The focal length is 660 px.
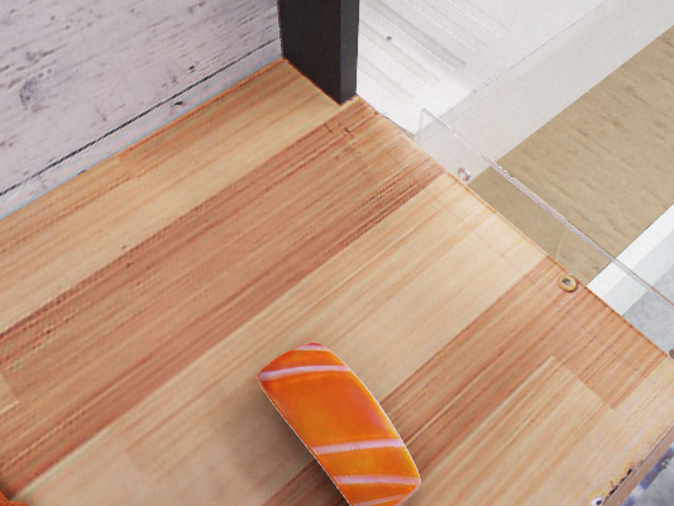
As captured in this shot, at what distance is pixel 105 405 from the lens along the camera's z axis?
250 millimetres

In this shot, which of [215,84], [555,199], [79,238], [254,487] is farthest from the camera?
[555,199]

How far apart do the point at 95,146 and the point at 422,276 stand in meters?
0.159

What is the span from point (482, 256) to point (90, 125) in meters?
0.181

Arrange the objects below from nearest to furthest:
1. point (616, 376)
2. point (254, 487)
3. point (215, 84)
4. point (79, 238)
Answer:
1. point (254, 487)
2. point (616, 376)
3. point (79, 238)
4. point (215, 84)

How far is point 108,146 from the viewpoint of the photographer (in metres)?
0.306

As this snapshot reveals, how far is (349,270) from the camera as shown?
280 millimetres

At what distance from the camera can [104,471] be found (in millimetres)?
237

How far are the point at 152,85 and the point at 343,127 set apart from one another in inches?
3.57

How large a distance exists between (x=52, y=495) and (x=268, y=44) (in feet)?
0.738

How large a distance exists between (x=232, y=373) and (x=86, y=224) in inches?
3.87

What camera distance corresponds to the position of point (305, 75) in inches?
13.38

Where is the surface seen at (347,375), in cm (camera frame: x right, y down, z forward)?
(0.4, 4.3, 23.2)

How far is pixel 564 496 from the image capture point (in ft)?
0.765

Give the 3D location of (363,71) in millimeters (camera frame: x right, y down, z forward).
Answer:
(14, -95, 342)

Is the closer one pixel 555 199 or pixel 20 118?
pixel 20 118

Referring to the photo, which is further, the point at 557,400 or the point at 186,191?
the point at 186,191

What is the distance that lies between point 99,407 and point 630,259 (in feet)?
1.096

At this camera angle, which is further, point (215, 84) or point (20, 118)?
point (215, 84)

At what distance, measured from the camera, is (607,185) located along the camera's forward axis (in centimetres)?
45.5

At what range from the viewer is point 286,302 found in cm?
27.2

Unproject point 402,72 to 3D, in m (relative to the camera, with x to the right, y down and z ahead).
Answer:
(0.034, -0.094, 0.341)

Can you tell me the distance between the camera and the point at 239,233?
290mm
